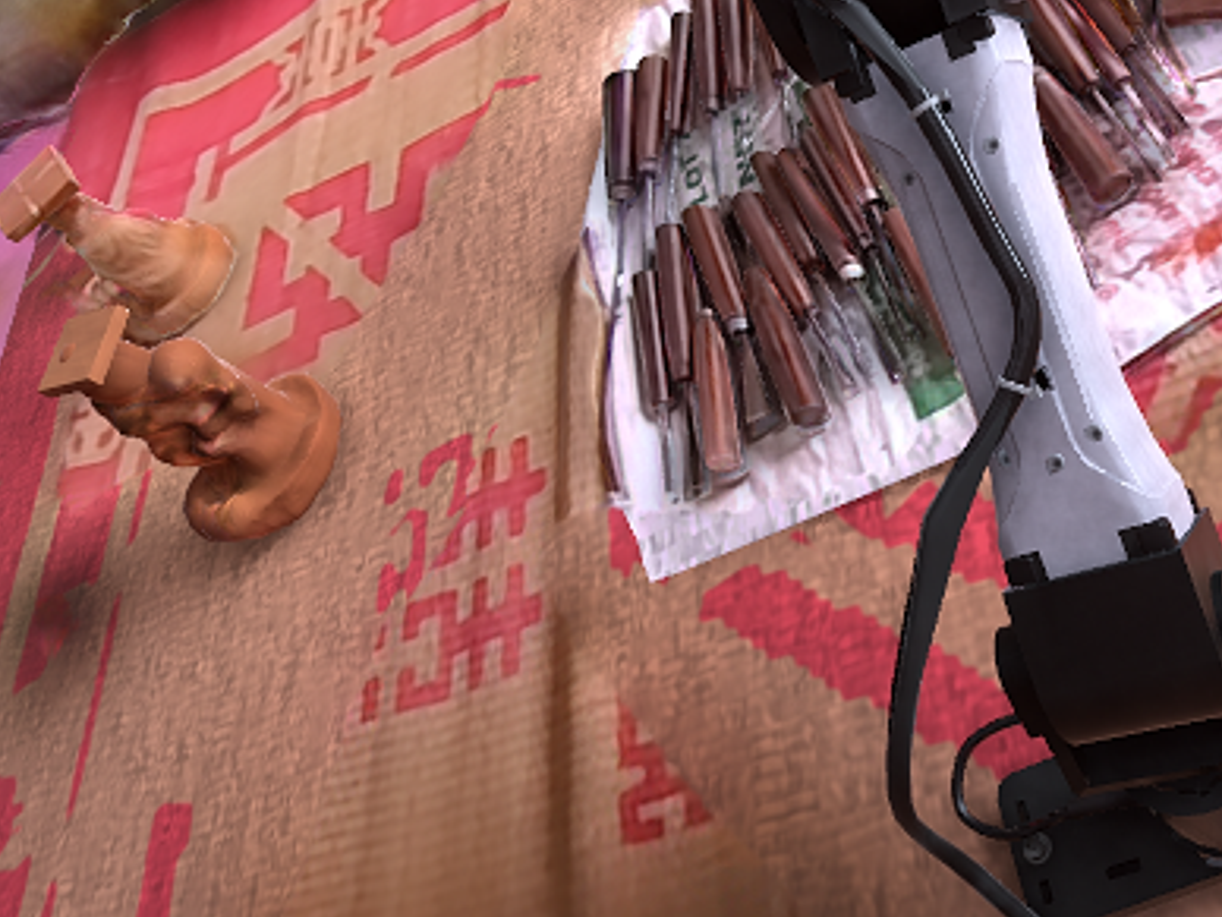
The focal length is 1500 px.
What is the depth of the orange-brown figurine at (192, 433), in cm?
96.5
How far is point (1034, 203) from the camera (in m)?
0.526
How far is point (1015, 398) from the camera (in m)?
0.510
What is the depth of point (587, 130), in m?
1.085
